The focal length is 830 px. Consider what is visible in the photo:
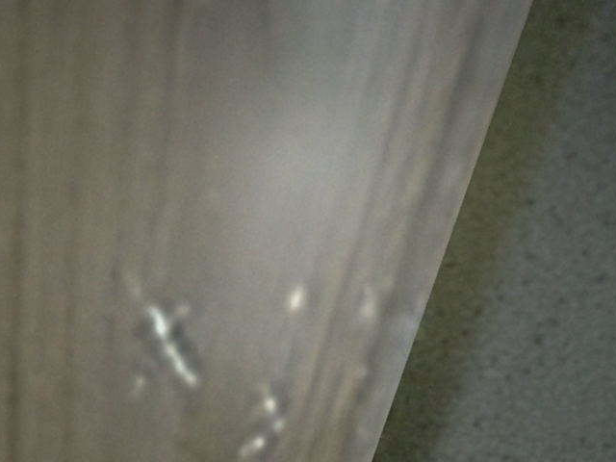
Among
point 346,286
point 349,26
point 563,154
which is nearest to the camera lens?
point 349,26

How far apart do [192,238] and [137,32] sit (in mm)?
45

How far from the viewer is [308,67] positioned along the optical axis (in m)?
0.17

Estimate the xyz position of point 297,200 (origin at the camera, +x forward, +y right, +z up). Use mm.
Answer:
(176, -2, 6)

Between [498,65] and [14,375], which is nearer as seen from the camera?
[498,65]

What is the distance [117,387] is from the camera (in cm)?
19.3

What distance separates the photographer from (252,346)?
18.9 cm

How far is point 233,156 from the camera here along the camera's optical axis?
173mm

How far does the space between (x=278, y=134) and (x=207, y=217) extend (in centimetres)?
2.4

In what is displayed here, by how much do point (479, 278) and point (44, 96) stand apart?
100.6 cm

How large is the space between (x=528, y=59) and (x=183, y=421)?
916mm

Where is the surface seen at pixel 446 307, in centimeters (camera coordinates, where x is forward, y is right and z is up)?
(114.5, 19.1, -10.6)

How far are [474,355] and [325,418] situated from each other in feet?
3.32

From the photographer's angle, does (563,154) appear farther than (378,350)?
Yes

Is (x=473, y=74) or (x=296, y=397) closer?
(x=473, y=74)

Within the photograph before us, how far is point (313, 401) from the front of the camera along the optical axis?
0.19 meters

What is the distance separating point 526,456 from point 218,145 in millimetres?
1166

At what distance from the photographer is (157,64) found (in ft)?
0.55

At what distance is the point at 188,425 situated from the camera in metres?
0.20

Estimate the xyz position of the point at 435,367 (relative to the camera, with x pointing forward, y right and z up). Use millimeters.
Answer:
(1179, 182, -194)

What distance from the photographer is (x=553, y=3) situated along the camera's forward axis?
1.00 metres

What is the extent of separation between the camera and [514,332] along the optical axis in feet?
3.79

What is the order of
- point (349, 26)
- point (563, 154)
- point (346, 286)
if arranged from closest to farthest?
point (349, 26)
point (346, 286)
point (563, 154)
